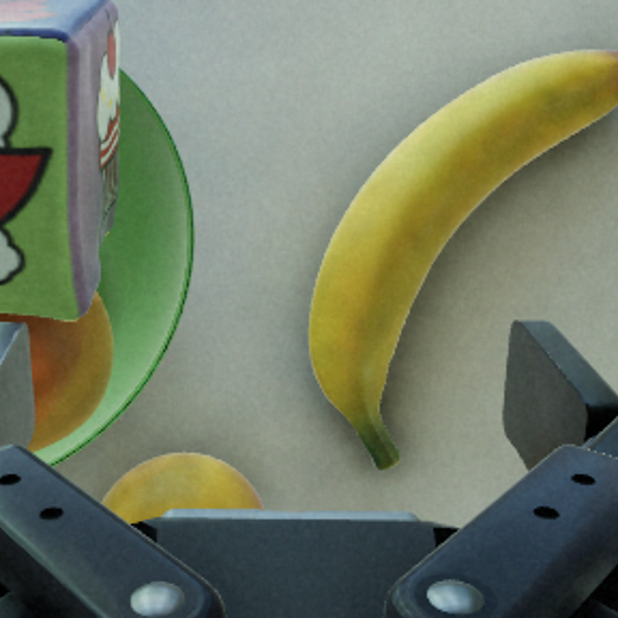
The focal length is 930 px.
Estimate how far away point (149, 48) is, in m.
0.382
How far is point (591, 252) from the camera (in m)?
0.360
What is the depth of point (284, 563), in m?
0.097
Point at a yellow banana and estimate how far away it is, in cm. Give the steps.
Location: (368, 333)
Edge pixels: (330, 403), (548, 56)
Size in the image = √((548 − 330)² + (403 − 56)²) = 410 px
Actual size ≈ 14.9 cm
Depth = focal length × actual size / size in the image = 930 × 14.9 / 410 = 33.8 cm
